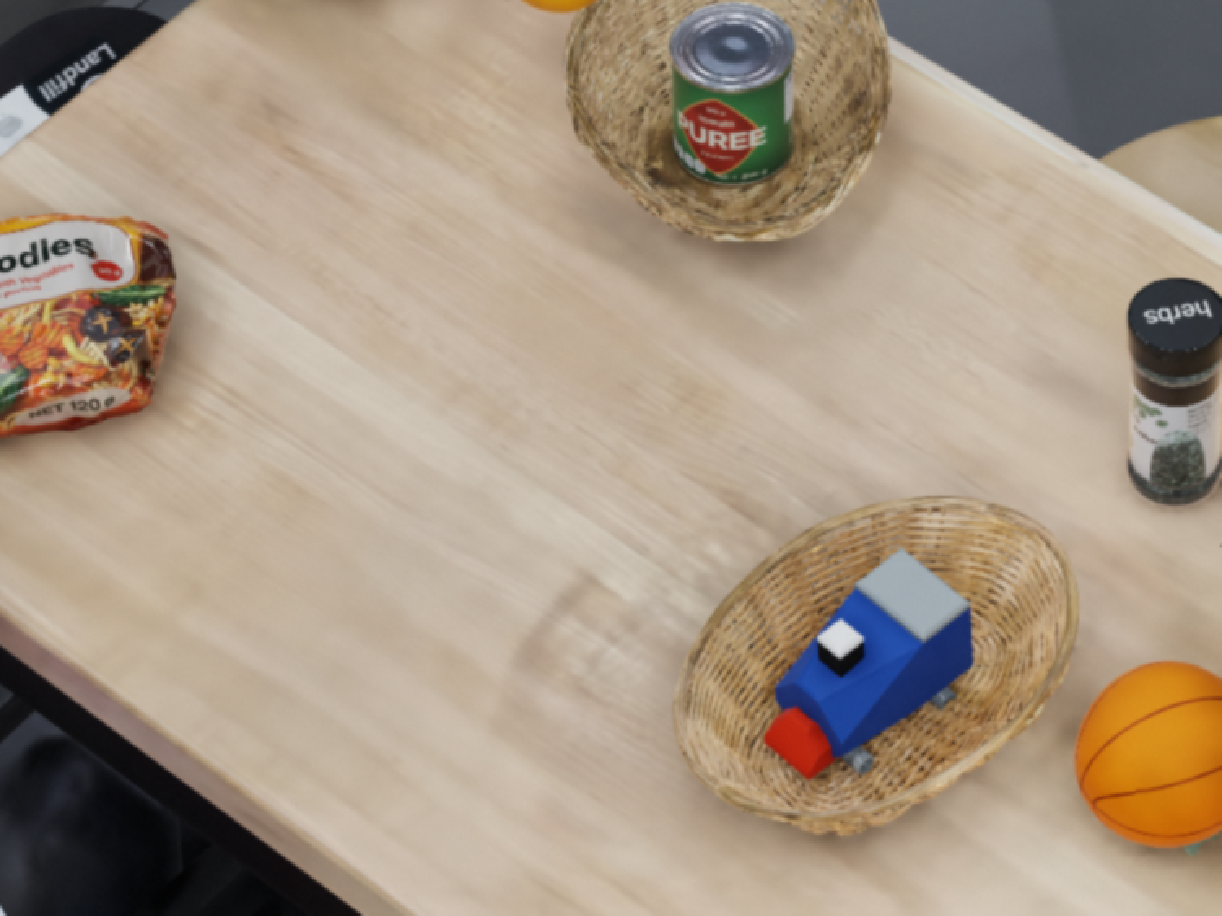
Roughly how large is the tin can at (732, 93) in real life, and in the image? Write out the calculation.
Physical size ≈ 10.0 cm
Endpoints: (732, 1), (732, 188)
Size in the image = 188 − 1 = 187 px
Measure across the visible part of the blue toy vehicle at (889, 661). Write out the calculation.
Physical size ≈ 11.7 cm
Endpoints: (800, 772), (950, 586)
Size in the image = √((950 − 800)² + (772 − 586)²) = 239 px
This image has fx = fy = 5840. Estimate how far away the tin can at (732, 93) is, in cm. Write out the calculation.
Depth = focal length × physical size ÷ size in the image = 5840 × 10.0 ÷ 187 = 312.3 cm
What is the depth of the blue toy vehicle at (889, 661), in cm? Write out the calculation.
Depth = focal length × physical size ÷ size in the image = 5840 × 11.7 ÷ 239 = 285.9 cm
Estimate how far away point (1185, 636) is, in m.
2.917
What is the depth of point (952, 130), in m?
3.163
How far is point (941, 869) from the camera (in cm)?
283.4
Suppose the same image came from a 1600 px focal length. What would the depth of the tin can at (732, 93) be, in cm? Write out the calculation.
Depth = focal length × physical size ÷ size in the image = 1600 × 10.0 ÷ 187 = 85.6 cm
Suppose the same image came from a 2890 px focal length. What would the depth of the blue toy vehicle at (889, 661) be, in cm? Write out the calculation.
Depth = focal length × physical size ÷ size in the image = 2890 × 11.7 ÷ 239 = 141.5 cm
